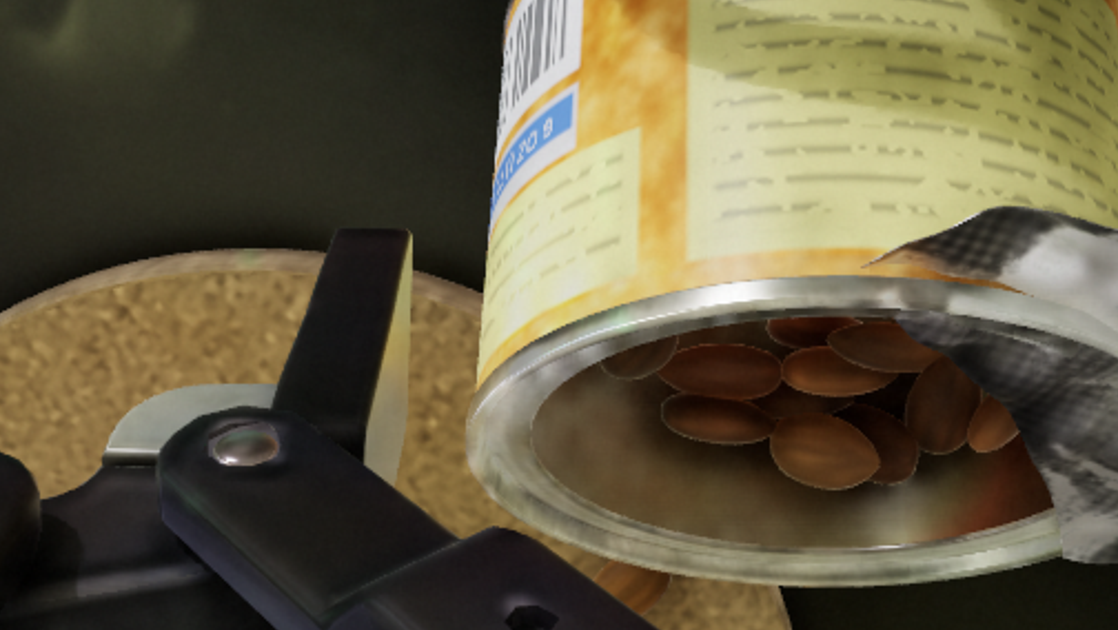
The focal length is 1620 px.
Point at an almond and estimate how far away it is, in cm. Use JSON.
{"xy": [810, 444], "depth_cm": 22.5}
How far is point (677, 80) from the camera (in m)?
0.177
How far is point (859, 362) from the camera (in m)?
0.221
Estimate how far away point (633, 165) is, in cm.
17.4
